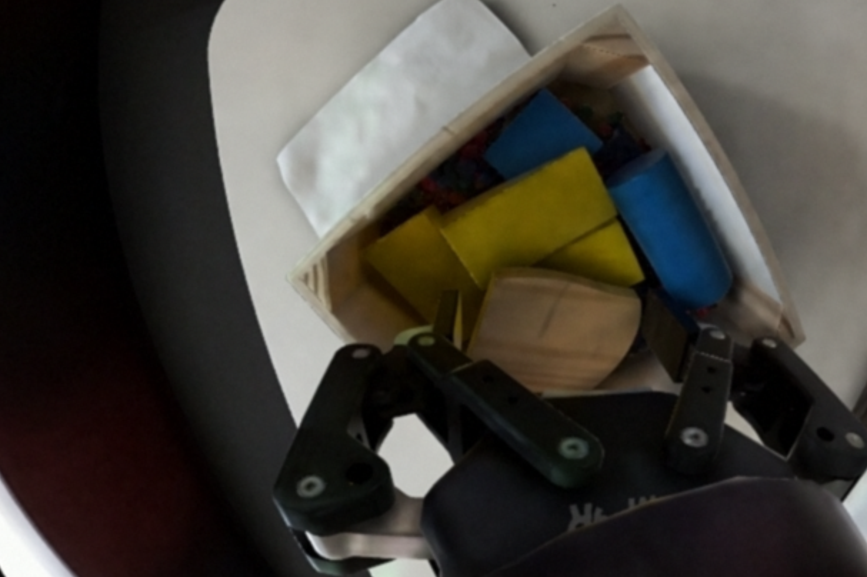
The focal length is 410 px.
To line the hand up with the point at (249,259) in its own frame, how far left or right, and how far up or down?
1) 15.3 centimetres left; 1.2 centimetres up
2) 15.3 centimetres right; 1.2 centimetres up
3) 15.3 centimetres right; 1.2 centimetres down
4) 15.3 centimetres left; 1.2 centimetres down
1
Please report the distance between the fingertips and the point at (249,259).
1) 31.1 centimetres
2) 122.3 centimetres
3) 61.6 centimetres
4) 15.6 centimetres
4
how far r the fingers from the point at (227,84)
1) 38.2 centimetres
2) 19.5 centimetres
2
